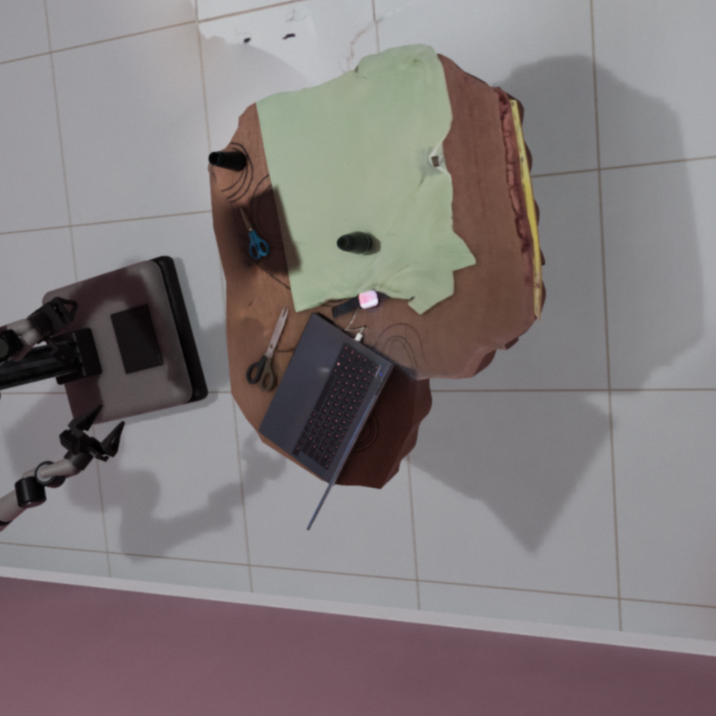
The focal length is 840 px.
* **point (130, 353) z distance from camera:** 2.68 m
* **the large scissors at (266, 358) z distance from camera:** 1.96 m
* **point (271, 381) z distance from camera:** 1.95 m
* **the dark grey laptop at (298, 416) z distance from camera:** 1.93 m
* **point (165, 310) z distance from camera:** 2.66 m
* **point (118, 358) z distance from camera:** 2.71 m
